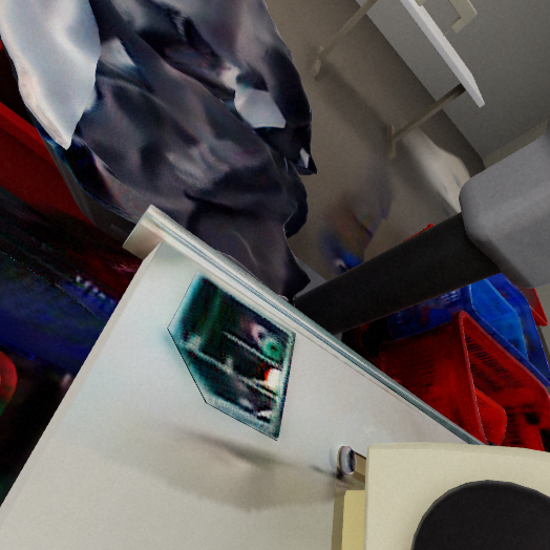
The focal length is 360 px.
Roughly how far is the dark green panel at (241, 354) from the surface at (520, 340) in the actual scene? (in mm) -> ~1673 millimeters
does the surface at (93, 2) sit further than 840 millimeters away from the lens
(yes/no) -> no
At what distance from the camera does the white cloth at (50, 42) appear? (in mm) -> ~428 millimeters
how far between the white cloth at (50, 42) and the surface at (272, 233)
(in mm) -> ~382 millimeters
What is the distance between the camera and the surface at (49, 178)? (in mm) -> ~525 millimeters
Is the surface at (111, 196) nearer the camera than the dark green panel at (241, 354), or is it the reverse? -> the dark green panel at (241, 354)
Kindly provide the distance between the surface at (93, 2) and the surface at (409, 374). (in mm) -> ~1180 millimeters
